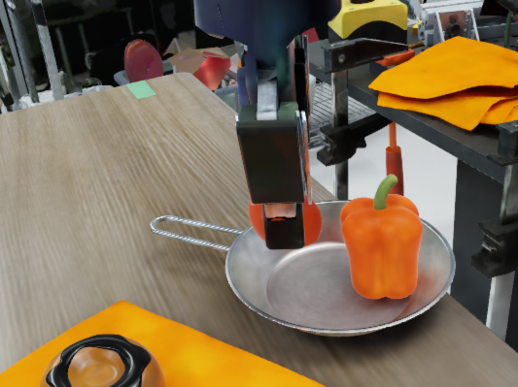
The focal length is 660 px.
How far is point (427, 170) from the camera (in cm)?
197.4
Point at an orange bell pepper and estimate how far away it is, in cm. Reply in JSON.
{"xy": [365, 233], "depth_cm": 37.0}
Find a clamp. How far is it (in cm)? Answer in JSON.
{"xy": [344, 144], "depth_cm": 73.6}
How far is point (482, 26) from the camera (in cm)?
73.9
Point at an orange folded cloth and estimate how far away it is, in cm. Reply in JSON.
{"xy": [475, 94], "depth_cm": 59.6}
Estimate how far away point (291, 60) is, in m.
0.32
